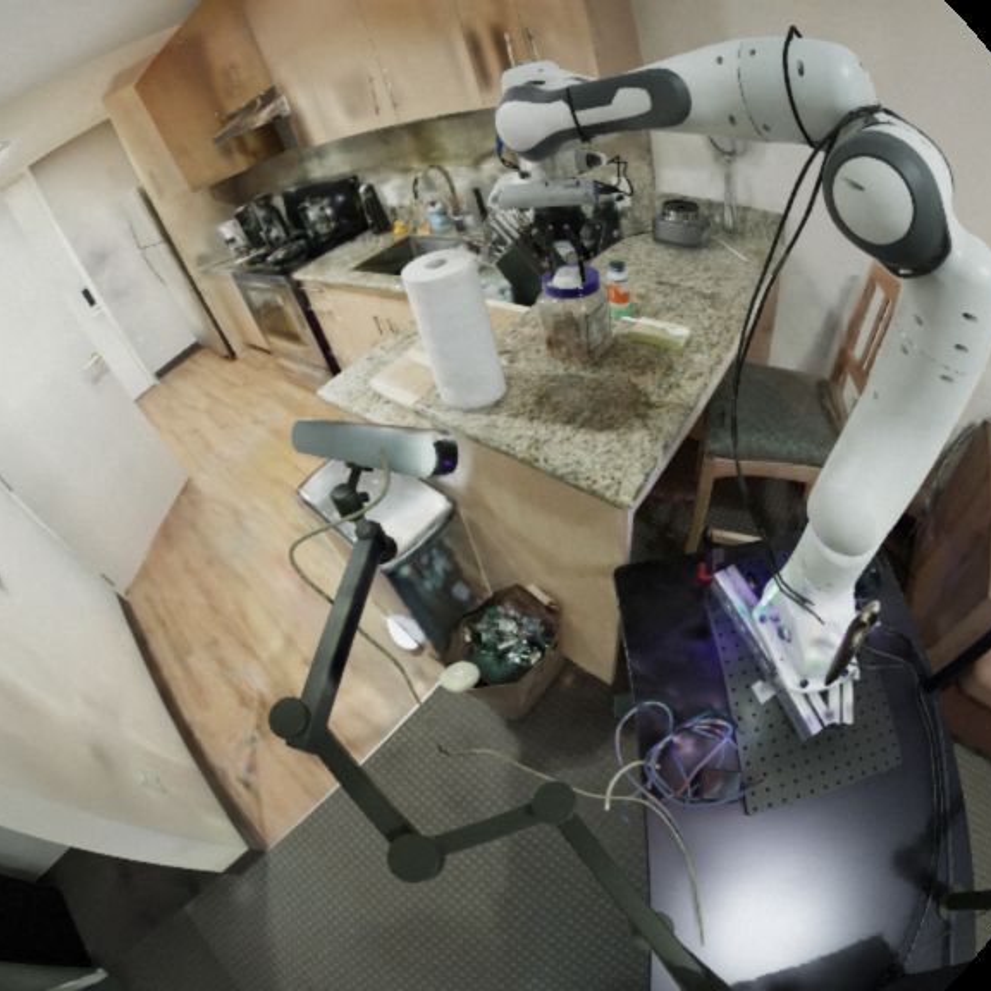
Q1. Which one is farther, camera-wise: the container at <584, 319> or the white paper towel roll?
Options: the container | the white paper towel roll
A1. the container

Q2. What's the actual width of the white paper towel roll?
Options: 48.6 cm | 24.6 cm | 6.3 cm | 12.5 cm
A2. 12.5 cm

